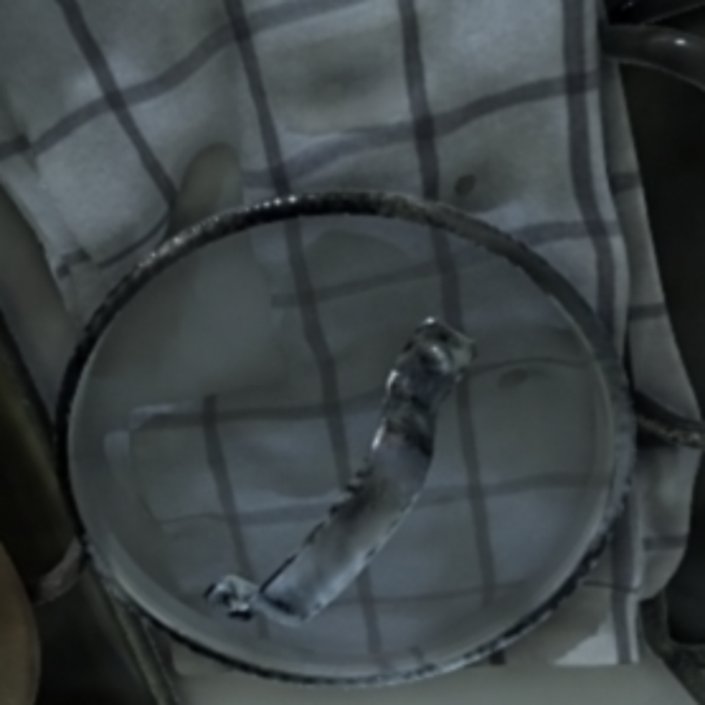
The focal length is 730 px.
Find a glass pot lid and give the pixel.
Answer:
[414, 356]

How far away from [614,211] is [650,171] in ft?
0.106

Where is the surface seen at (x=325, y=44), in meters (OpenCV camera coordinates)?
(-0.009, -0.075, 0.186)

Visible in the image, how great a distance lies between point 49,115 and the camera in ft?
0.619

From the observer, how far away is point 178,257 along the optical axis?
0.190 m

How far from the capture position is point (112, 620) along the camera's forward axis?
10.33 inches

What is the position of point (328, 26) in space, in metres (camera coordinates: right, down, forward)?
(-0.008, -0.079, 0.184)

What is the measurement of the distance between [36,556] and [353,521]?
0.499ft

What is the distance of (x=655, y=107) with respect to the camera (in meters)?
0.226

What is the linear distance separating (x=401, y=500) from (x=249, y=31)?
12.3 centimetres

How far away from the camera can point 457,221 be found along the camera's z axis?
0.636ft

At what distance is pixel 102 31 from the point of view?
0.183 metres

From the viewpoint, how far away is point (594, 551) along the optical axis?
234 mm

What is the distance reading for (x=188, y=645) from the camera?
0.789 feet
